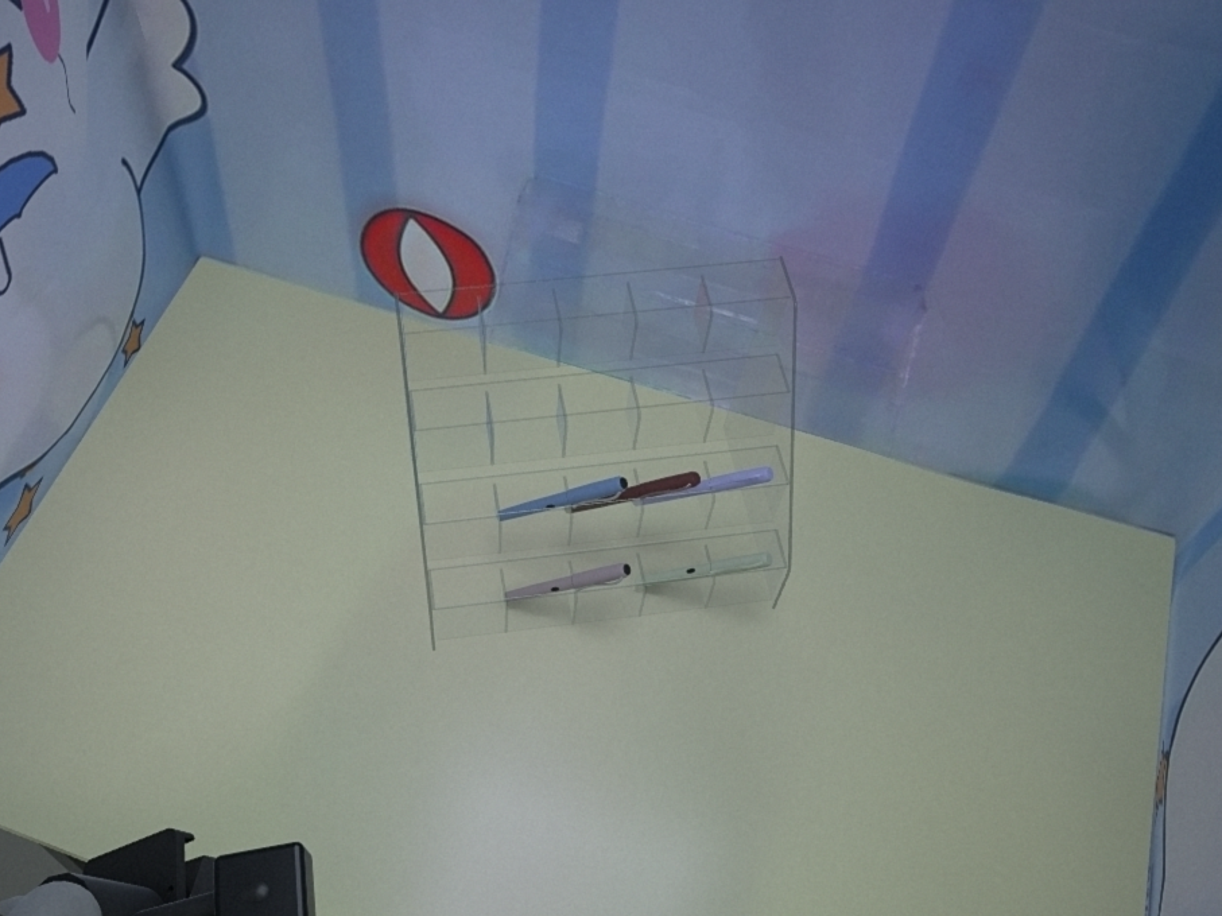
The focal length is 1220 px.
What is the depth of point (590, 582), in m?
1.03
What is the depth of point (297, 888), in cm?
54.7
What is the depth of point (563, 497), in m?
1.02
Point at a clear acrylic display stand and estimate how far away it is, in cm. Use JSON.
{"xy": [550, 406], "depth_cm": 103.9}
